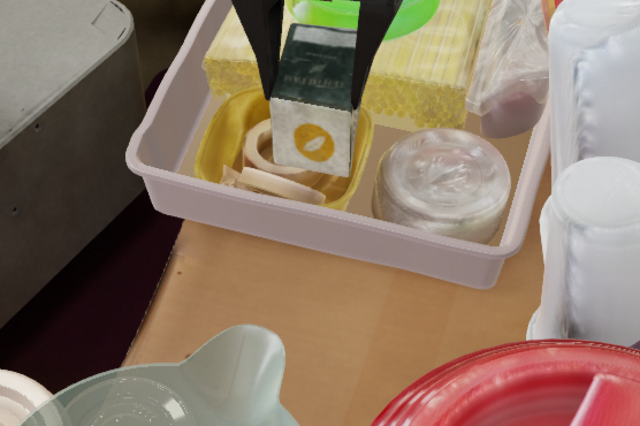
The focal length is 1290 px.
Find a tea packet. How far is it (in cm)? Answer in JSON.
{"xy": [301, 115], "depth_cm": 79.9}
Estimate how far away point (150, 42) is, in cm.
157.1
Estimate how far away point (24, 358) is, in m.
1.236
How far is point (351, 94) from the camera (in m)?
0.785
